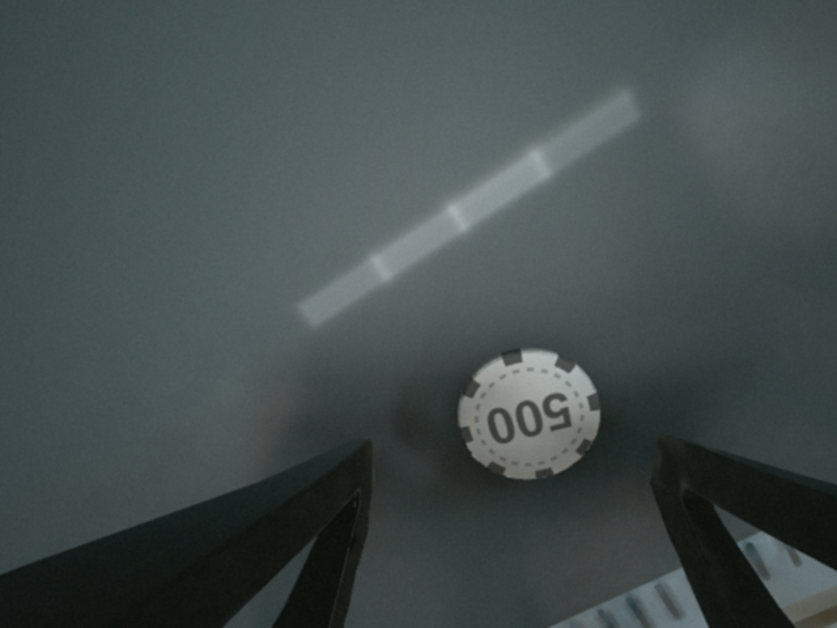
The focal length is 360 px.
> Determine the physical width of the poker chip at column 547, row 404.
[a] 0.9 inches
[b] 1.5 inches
[b] 1.5 inches
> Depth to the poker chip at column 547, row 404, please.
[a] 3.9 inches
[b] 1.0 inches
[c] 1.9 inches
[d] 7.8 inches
[a] 3.9 inches
